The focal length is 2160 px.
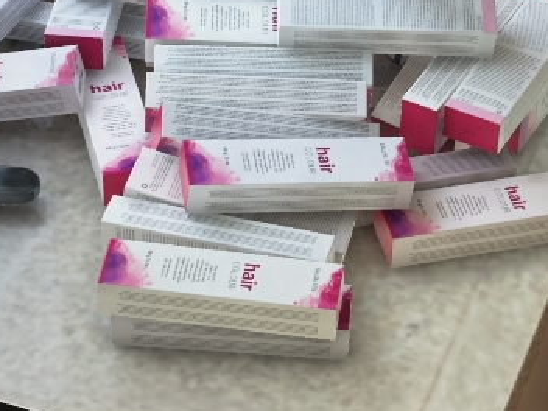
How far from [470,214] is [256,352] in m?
0.195

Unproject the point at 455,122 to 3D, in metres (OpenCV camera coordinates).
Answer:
(0.134, -0.062, 1.593)

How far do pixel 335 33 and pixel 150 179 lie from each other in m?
0.182

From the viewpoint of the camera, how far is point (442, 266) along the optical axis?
156.8 cm

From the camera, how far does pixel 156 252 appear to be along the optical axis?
1.488 metres

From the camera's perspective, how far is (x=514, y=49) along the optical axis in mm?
1640

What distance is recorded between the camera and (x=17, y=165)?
5.387 feet

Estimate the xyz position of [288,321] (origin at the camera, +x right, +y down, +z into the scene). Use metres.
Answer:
(0.010, 0.079, 1.463)

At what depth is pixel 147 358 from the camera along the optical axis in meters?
1.495

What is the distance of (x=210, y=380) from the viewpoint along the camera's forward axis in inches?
58.29

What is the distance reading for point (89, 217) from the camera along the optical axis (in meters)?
1.601

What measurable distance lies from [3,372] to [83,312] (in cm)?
7.8

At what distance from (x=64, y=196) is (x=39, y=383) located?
7.49 inches

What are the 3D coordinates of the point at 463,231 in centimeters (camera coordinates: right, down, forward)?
(13.7, 1.9, 155.8)

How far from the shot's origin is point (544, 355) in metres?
1.867

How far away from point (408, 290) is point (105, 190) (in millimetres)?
238

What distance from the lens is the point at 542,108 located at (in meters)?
1.681
